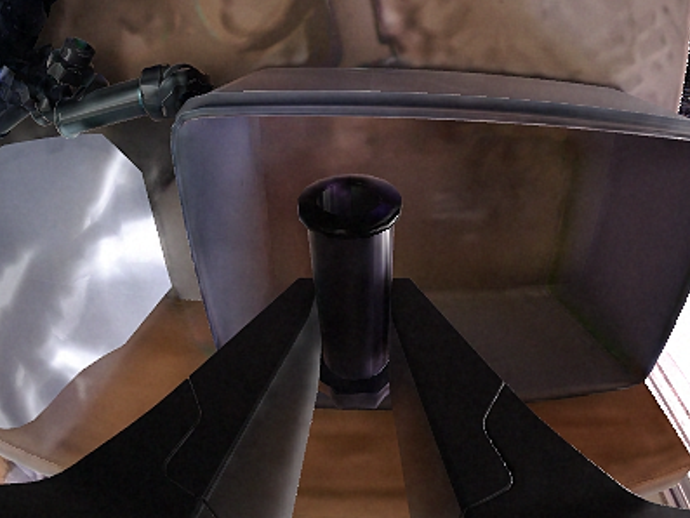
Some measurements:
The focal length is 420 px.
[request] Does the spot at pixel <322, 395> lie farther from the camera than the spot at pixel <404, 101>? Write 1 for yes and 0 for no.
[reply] 1
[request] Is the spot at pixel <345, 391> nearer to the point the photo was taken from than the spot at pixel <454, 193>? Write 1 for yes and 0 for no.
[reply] 1
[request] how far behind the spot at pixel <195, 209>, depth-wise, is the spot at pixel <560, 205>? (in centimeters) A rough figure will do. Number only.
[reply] 5
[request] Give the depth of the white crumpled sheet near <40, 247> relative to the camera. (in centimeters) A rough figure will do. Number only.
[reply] 12
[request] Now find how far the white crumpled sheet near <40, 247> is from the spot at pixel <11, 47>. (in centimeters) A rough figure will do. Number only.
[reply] 8
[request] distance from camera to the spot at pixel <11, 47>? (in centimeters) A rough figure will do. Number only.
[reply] 11
